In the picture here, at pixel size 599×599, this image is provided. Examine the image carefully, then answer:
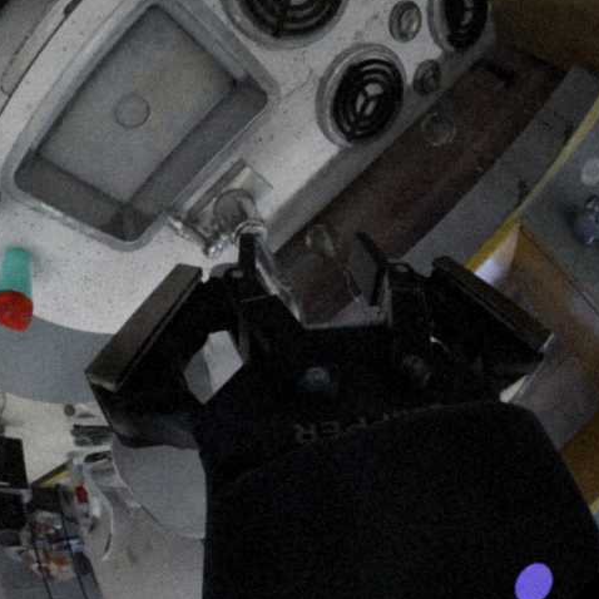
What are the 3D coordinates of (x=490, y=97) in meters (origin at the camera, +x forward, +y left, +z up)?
(0.354, -0.280, 0.259)

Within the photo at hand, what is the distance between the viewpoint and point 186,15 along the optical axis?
0.193 meters

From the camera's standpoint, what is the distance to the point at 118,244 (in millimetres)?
330

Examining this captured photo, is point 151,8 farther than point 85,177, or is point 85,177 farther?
point 85,177

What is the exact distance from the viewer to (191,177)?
31.8cm

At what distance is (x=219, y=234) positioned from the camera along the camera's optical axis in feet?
1.083

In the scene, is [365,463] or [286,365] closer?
[365,463]

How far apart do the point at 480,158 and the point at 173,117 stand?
1.230 ft

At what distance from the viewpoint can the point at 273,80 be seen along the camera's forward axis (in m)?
0.271

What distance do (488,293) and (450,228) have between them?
0.257m

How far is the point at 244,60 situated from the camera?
0.240 metres

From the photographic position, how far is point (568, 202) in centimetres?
16.2

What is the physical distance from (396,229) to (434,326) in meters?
0.283

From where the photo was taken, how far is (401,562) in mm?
29

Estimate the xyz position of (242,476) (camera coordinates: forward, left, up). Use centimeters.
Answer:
(5.1, 0.8, -3.0)

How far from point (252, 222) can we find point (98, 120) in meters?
0.201

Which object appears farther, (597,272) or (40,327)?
(40,327)
